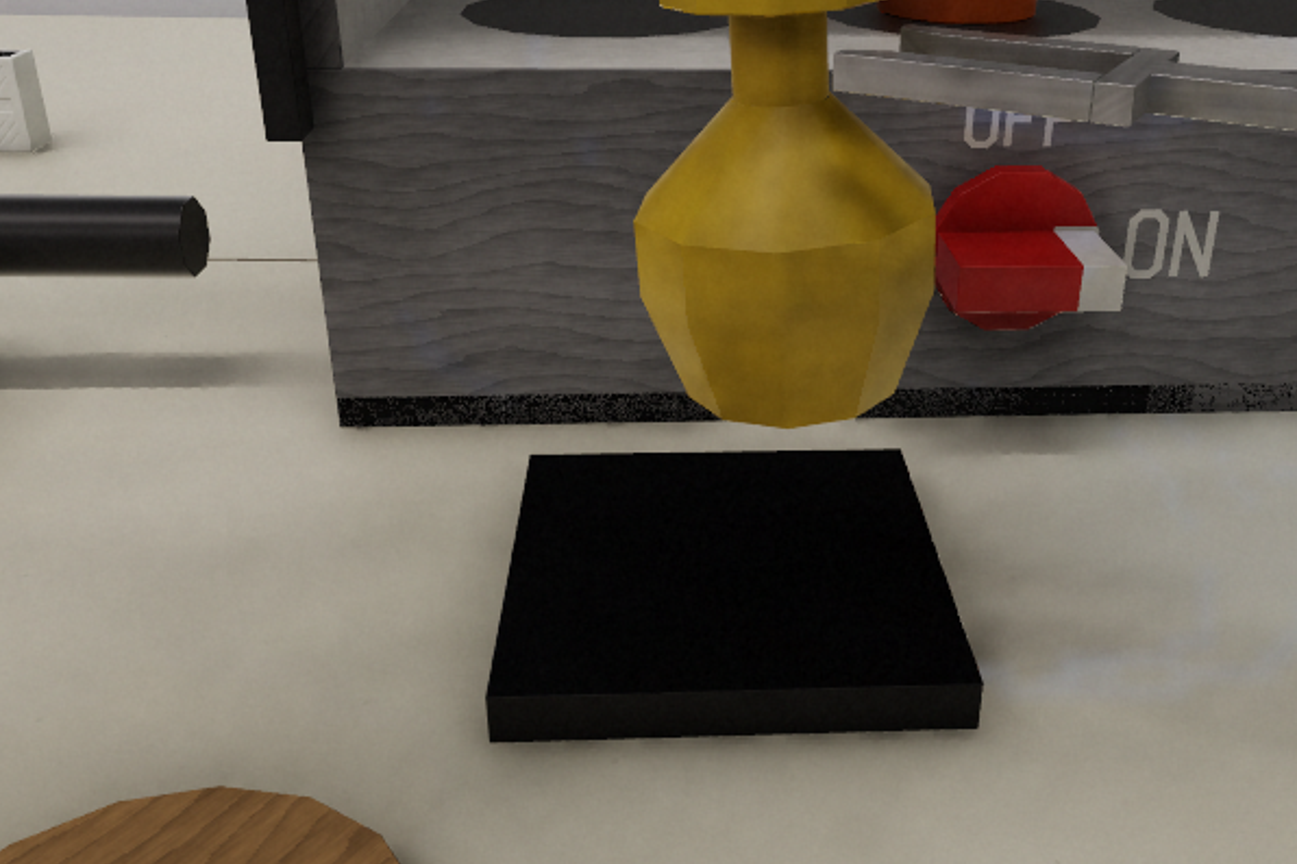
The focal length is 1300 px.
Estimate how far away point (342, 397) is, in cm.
28.7
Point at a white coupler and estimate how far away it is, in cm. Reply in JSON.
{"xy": [25, 127], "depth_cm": 47.8}
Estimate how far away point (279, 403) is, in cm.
30.2
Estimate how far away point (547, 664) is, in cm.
20.2
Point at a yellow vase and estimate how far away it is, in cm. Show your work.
Position in the image: (762, 262)
Endpoints: (644, 197), (928, 185)
Size in the image = √((928 − 644)² + (197 − 185)²) = 284 px
Physical size ≈ 4.2 cm
Distance from the camera = focal length × physical size ÷ size in the image = 1300 × 4.2 ÷ 284 = 19.2 cm
